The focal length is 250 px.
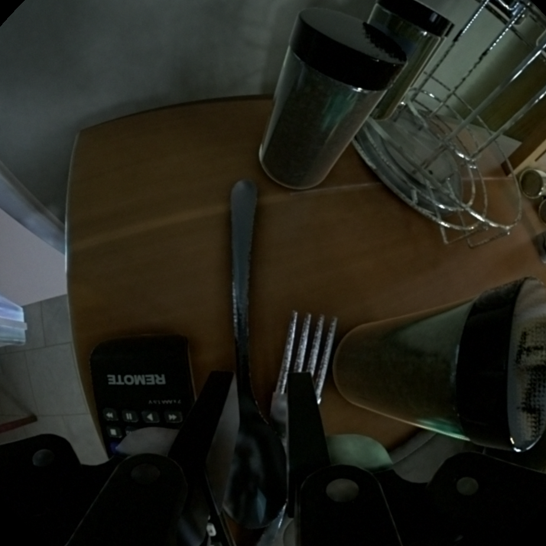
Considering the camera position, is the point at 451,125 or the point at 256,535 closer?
the point at 256,535

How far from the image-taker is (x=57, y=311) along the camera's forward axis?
81.6 centimetres

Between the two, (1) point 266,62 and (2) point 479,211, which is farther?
(2) point 479,211

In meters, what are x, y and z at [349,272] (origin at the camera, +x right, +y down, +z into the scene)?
(0.041, 0.000, 0.131)

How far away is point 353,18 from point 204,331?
0.15 metres

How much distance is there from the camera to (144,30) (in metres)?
0.09

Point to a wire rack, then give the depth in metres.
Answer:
(416, 175), 0.151 metres

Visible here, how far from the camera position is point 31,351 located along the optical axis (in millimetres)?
732

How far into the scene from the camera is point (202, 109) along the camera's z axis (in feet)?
0.47

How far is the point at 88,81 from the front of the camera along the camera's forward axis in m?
0.11

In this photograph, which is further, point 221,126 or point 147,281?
point 221,126

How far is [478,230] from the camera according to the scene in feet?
0.34

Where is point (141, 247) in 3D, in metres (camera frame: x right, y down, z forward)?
(-0.067, -0.013, 0.115)

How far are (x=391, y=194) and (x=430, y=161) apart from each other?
3.8 cm

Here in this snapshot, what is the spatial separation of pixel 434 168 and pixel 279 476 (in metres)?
0.23

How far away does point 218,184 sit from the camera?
0.432 feet

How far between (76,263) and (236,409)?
0.11 metres

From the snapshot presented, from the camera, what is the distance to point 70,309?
99 millimetres
